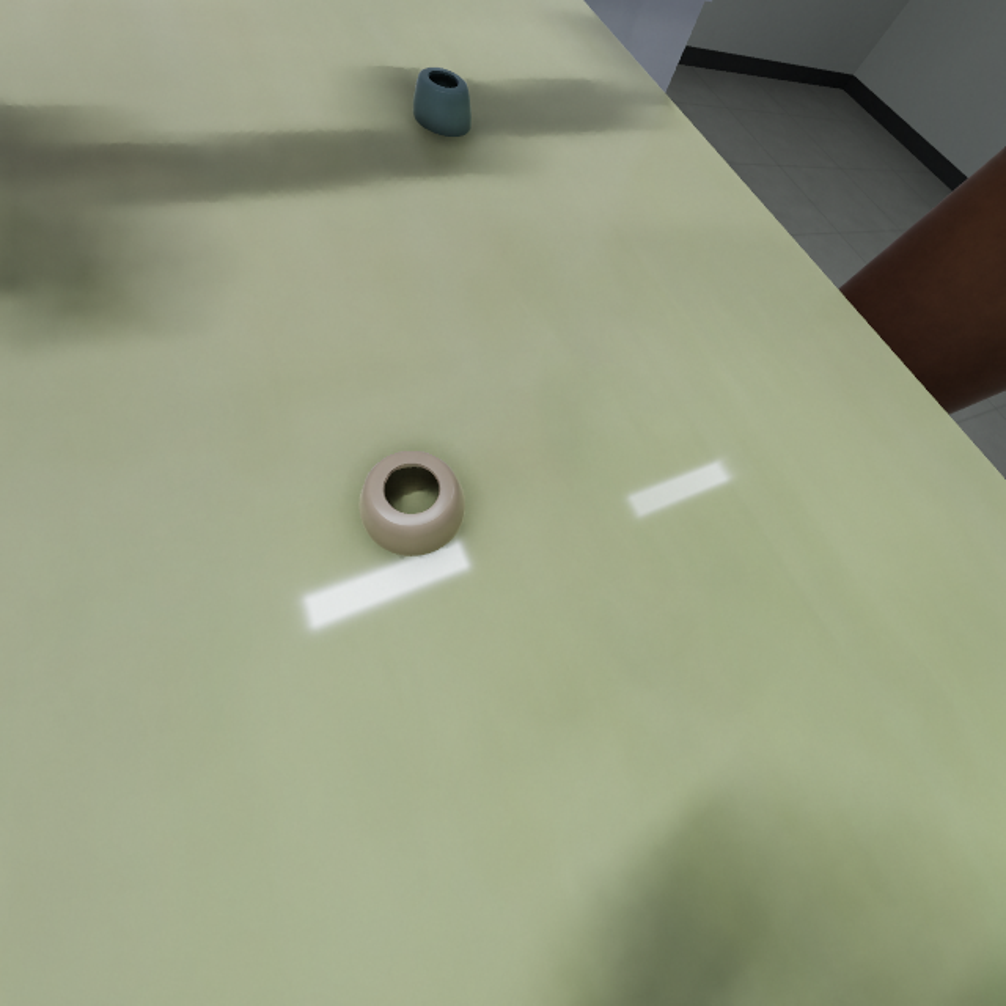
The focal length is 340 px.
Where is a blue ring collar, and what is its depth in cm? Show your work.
Location: (437, 115)
Edge pixels: (413, 102), (469, 102)
Apparent size = 469 - 413 = 56 px
Actual size: about 3.5 cm
Depth = focal length * actual size / apparent size = 340 * 3.5 / 56 = 21.2 cm
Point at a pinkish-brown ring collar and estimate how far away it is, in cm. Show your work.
Location: (428, 538)
Edge pixels: (358, 503), (464, 503)
Apparent size = 464 - 358 = 106 px
Actual size: about 3.5 cm
Depth = focal length * actual size / apparent size = 340 * 3.5 / 106 = 11.2 cm
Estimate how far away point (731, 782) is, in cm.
11.8
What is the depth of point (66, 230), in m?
0.14
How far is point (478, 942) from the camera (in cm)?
9.1
